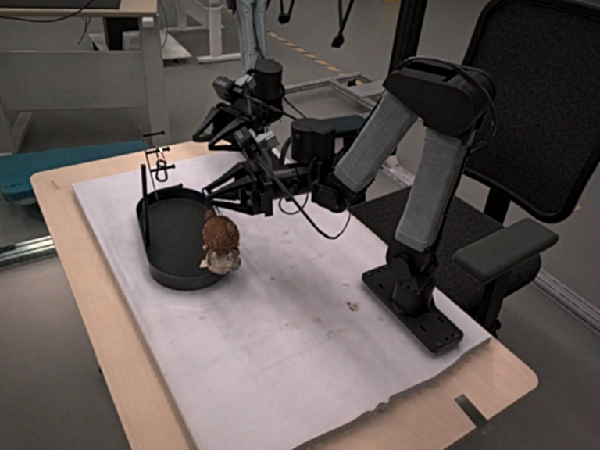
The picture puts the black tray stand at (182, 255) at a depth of 0.95 meters.
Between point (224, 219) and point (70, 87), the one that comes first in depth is point (224, 219).
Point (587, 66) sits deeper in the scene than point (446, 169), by 0.54 meters.
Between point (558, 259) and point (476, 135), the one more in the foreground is point (476, 135).
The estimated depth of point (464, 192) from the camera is 2.43 meters.
